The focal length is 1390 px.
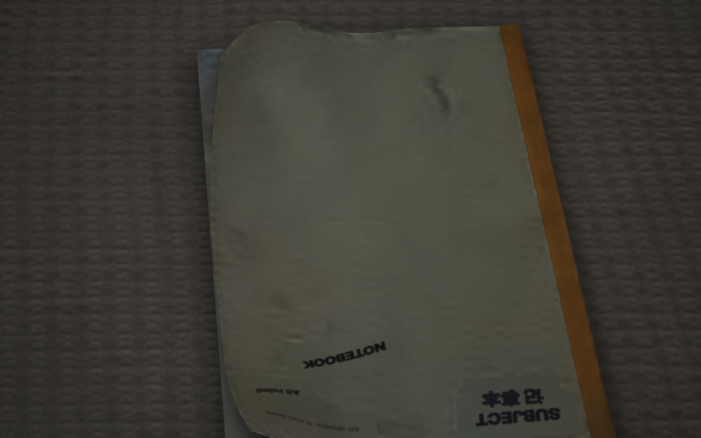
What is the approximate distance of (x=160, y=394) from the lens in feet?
1.751

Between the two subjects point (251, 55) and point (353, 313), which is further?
point (251, 55)

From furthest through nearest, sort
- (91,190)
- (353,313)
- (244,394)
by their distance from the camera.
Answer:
1. (91,190)
2. (353,313)
3. (244,394)

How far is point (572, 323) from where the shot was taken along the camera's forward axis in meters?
0.542

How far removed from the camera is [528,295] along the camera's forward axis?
1.801ft

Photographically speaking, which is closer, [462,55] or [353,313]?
[353,313]

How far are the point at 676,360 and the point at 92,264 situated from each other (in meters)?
0.237

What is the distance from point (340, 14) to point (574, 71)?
0.110 m

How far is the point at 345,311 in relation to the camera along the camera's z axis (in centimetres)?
54.3

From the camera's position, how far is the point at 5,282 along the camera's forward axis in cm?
55.9

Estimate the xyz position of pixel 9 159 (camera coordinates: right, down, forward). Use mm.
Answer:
(-145, -26, 591)

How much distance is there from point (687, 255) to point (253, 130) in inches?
7.38

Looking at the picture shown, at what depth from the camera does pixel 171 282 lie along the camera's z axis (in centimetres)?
56.0

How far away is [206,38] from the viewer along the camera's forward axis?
62.8 centimetres

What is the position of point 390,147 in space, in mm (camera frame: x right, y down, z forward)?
(17, -30, 586)

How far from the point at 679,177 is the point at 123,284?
0.238 m

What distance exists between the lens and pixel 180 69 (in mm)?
618

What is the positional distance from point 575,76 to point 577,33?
0.025m

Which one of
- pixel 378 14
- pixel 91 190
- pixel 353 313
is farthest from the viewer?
pixel 378 14

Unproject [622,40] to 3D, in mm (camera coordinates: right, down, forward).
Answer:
(124, -81, 631)

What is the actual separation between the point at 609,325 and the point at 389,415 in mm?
100

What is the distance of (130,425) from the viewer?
52.7 cm

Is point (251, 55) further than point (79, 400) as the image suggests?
Yes
